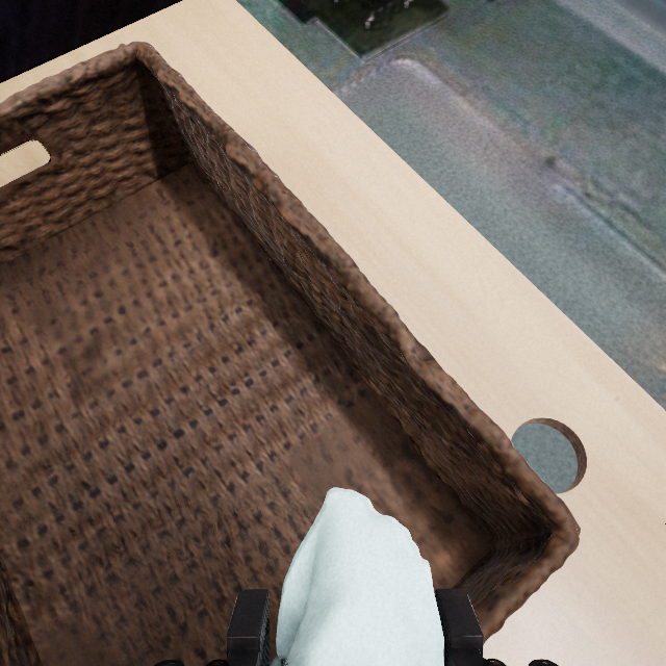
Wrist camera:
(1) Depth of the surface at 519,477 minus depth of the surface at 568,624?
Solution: That's about -0.084 m.
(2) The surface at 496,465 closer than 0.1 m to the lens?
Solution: nope
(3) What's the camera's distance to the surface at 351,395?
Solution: That's 0.358 m.
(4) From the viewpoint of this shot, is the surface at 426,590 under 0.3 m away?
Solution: yep
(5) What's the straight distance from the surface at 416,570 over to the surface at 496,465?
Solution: I get 0.119 m.
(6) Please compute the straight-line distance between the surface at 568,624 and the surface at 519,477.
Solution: Straight line: 0.149 m.
